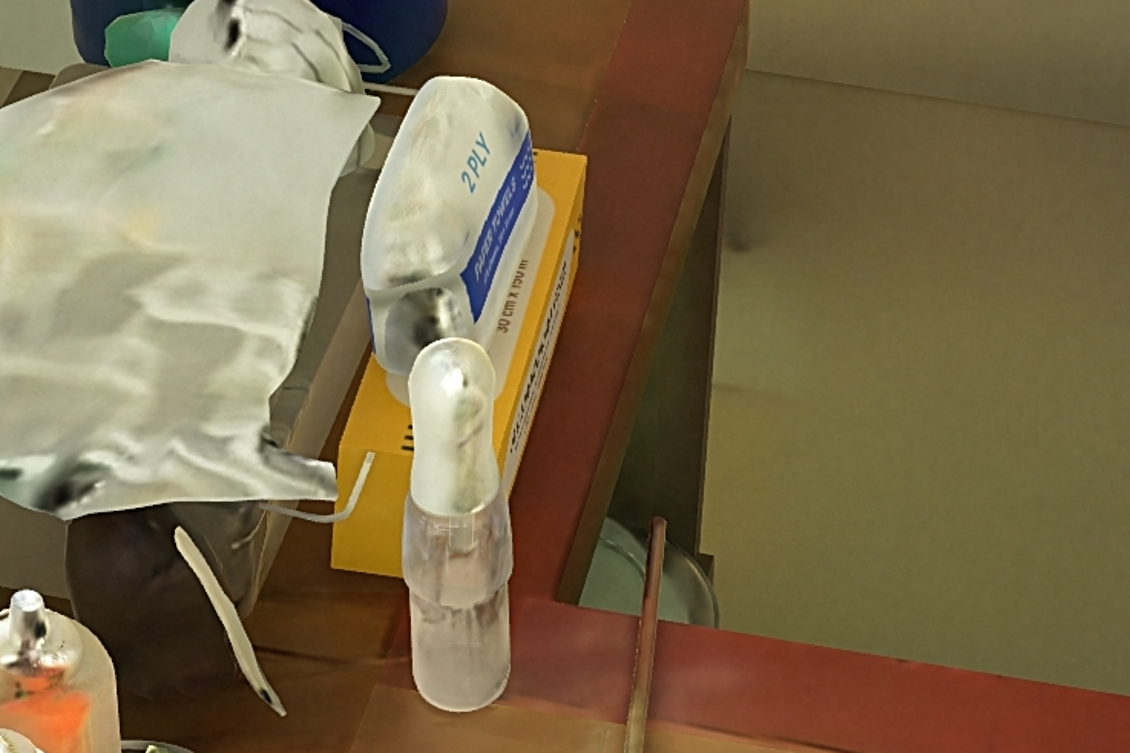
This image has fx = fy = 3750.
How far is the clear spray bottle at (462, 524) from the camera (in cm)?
238.3
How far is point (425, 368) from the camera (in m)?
2.297
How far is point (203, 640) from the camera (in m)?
2.433
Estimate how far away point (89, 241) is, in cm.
253.5
